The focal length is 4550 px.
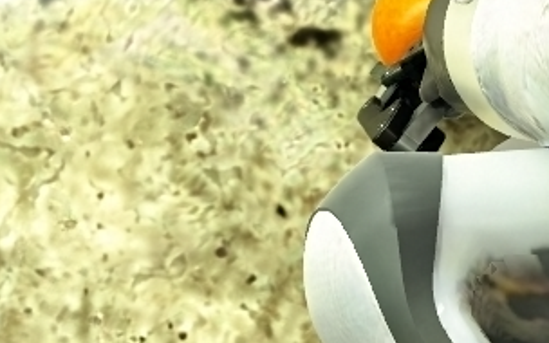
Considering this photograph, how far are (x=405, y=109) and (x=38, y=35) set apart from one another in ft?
0.727

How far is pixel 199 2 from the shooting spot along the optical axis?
2.147 meters

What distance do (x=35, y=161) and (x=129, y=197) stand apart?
48 millimetres

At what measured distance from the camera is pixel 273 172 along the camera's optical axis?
6.993 ft

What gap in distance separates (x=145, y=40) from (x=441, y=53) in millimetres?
230

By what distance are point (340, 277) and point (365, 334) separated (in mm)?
26

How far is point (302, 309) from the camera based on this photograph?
2120mm

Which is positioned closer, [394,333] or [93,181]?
[394,333]

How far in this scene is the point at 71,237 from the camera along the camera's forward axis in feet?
6.987

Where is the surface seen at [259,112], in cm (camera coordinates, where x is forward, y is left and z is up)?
(213.7, 0.7, 2.8)

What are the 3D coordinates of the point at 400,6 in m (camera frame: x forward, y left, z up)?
(2.069, -0.057, 0.075)

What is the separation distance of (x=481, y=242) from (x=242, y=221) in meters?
0.353

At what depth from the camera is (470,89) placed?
6.261 feet

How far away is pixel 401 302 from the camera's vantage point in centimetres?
176.9

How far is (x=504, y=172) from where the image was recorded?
181.2 cm

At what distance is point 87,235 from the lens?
2130 mm

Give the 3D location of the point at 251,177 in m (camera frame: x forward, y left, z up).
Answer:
(2.131, 0.011, -0.003)

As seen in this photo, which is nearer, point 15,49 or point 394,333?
point 394,333

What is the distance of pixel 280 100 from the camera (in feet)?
7.012

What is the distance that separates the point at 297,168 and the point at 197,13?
3.47 inches
